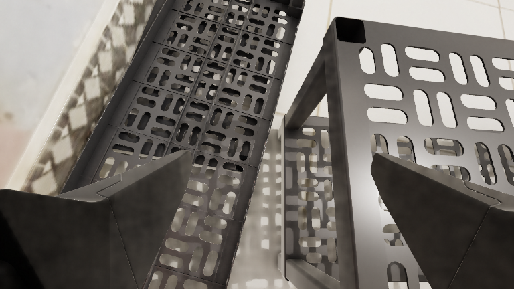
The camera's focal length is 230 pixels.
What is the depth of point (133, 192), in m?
0.069
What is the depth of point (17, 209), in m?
0.040
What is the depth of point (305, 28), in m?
0.467
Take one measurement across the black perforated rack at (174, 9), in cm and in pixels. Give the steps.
Actual size ~ 22.7 cm
Edge pixels: (103, 111), (263, 155)
Size in pixels = sqrt((263 - 103)**2 + (155 - 111)**2) = 166 px
